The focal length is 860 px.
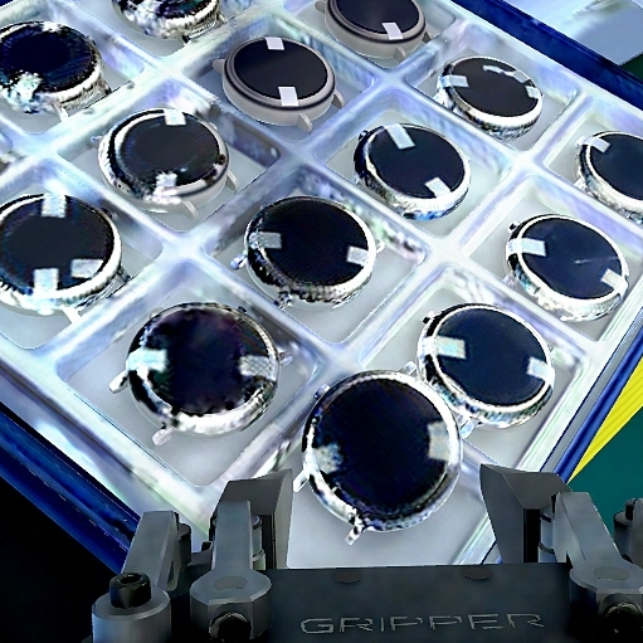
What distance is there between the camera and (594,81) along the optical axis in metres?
0.383

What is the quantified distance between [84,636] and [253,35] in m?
0.242

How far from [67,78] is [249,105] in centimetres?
6.6

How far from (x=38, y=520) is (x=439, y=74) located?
23.1cm

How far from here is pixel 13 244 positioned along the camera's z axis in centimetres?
26.6

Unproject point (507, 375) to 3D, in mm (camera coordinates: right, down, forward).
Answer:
(58, 17, 268)

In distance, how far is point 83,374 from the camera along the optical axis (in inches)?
10.15

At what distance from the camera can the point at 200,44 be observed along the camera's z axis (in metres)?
0.342

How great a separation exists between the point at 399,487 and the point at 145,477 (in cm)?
6.9

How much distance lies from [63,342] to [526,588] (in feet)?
0.542

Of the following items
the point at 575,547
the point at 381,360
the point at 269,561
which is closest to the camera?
the point at 575,547

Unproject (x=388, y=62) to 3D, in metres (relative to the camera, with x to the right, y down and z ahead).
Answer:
(0.029, -0.113, 0.373)

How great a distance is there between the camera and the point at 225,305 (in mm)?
267

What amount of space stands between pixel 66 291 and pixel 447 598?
171 mm

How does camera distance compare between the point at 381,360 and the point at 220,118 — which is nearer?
the point at 381,360

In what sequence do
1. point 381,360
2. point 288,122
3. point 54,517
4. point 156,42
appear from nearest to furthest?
1. point 54,517
2. point 381,360
3. point 288,122
4. point 156,42

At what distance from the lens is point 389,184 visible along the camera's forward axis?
0.310 meters

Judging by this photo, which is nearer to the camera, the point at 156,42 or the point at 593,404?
the point at 593,404

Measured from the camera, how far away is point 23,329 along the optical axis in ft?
0.865

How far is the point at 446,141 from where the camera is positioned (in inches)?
12.94

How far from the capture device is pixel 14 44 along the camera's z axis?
1.046 feet

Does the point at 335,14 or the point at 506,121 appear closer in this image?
the point at 506,121

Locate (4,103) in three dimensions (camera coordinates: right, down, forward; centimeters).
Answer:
(-11.4, -7.8, 31.1)
